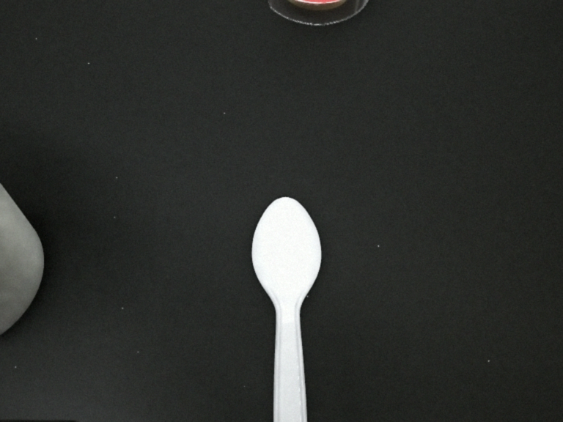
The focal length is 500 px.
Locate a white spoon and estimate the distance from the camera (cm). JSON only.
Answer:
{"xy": [286, 277], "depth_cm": 21.2}

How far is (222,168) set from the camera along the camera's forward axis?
249 mm

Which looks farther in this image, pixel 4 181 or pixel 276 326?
pixel 4 181

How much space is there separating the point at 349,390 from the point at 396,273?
55mm

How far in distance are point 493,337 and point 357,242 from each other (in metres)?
0.069

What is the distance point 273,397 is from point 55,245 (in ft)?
0.390

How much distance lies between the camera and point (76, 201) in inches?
9.44

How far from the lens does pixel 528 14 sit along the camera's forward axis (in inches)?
11.86

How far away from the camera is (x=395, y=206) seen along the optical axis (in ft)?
0.784

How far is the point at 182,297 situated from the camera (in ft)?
0.713

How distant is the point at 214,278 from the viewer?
0.727 ft

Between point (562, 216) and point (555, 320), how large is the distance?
0.172 feet

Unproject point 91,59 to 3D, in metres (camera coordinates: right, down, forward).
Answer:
(-0.107, -0.085, 0.283)

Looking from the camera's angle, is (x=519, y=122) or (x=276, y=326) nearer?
(x=276, y=326)

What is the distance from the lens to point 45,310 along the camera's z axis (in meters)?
0.215

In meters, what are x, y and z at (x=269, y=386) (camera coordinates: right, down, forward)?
(-0.005, 0.070, 0.200)

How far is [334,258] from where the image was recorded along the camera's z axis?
0.742 feet

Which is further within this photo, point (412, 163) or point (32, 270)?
point (412, 163)
